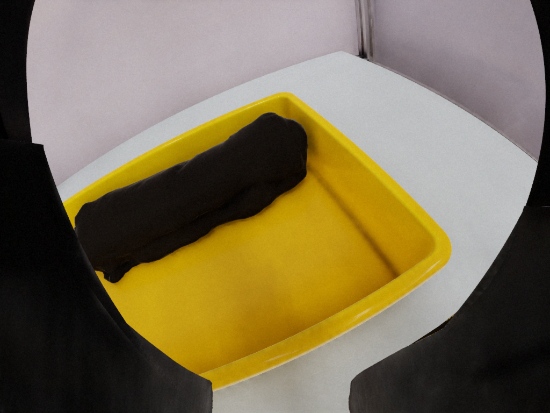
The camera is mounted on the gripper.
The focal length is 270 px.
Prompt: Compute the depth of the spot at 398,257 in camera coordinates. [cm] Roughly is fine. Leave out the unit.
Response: 19

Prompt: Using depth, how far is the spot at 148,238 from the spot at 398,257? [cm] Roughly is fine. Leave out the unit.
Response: 22

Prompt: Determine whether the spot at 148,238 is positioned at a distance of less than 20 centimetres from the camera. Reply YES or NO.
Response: NO

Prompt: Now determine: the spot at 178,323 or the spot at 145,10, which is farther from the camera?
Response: spot at 145,10

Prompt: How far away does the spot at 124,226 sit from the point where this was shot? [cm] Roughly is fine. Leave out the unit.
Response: 23

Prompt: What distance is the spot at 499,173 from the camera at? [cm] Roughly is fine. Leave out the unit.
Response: 24

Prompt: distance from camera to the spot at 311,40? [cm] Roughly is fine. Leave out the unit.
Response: 48

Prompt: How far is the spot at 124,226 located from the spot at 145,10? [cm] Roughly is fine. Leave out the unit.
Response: 35

